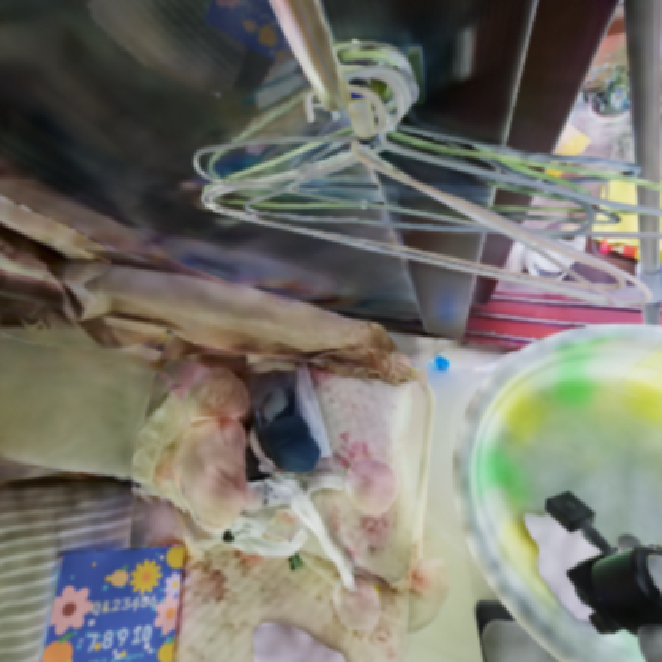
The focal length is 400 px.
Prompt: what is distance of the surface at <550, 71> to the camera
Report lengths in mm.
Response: Around 350 mm

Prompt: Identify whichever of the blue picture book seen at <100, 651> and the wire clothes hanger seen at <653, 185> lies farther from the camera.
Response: The blue picture book

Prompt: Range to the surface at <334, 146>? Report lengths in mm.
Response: Around 322 mm

